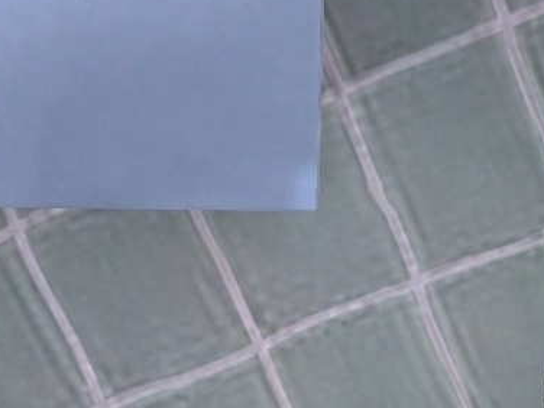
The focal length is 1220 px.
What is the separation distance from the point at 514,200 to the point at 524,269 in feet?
0.055

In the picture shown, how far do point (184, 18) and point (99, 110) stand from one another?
2.0 cm

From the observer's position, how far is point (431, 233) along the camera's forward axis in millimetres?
274

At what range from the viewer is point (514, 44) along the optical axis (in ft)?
0.860

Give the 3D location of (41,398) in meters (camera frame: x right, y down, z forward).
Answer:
(-0.053, 0.045, 0.279)

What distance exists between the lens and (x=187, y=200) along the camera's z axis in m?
0.193

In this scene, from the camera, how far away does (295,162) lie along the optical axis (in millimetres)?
192

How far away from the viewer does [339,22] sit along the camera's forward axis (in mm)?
259

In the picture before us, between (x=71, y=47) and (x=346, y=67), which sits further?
(x=346, y=67)

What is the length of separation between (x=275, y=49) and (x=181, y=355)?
11.0 cm

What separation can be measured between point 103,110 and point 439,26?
9.7 cm

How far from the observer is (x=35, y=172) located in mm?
191

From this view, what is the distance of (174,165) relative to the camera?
0.629ft

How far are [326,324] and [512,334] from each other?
0.141 feet

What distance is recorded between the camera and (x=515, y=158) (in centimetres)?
26.9

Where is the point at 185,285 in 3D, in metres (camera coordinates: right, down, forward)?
(-0.019, 0.018, 0.274)

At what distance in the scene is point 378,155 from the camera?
269 millimetres

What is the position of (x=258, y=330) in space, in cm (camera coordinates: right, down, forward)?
(-0.3, 2.9, 27.8)

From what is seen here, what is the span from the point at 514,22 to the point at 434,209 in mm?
44

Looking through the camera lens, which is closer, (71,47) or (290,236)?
(71,47)
